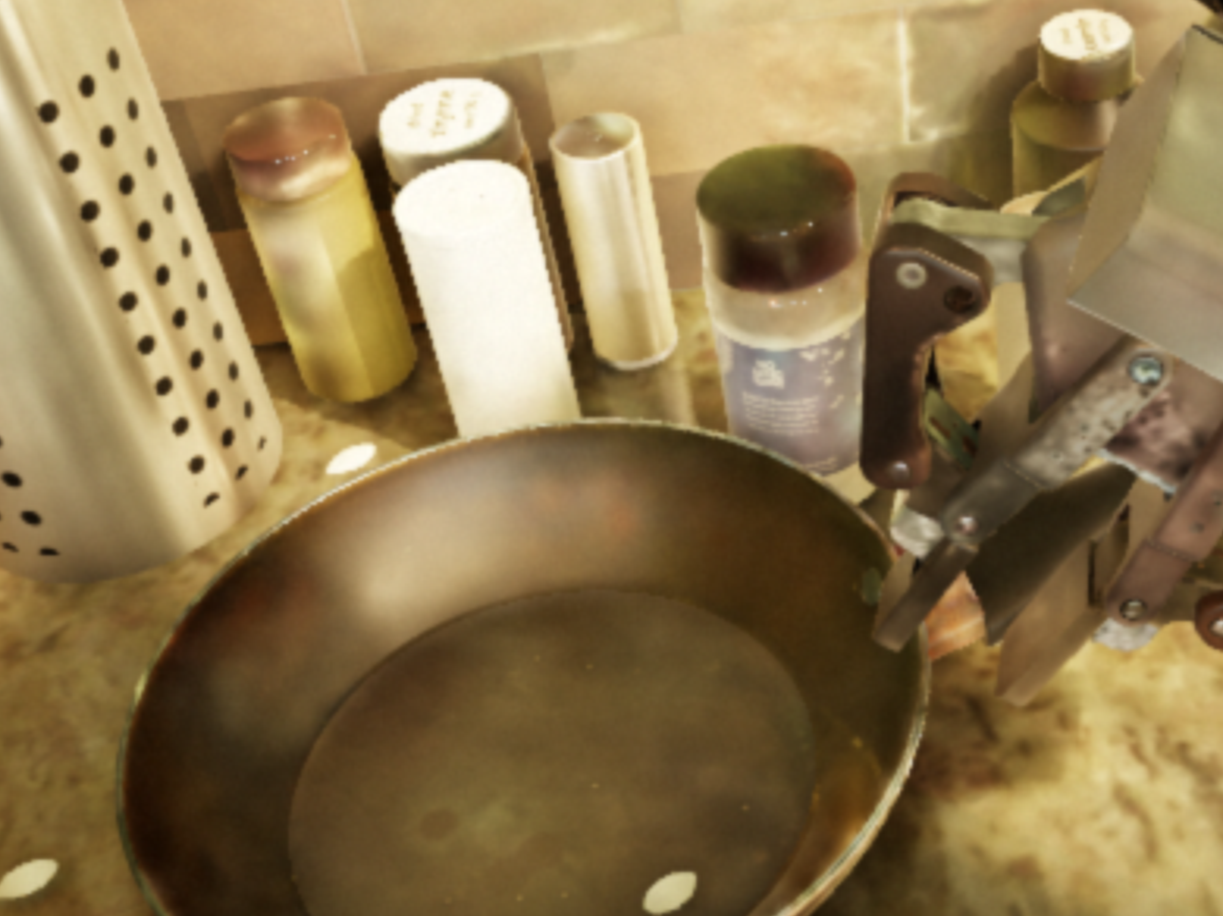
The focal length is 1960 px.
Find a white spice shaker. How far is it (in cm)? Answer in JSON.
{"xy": [518, 368], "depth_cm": 57.8}
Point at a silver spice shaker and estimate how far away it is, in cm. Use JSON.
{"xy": [600, 158], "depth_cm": 58.6}
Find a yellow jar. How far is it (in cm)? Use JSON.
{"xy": [346, 343], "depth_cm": 62.3}
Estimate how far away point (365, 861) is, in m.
0.496
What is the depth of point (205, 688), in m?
0.514
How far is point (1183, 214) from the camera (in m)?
0.247
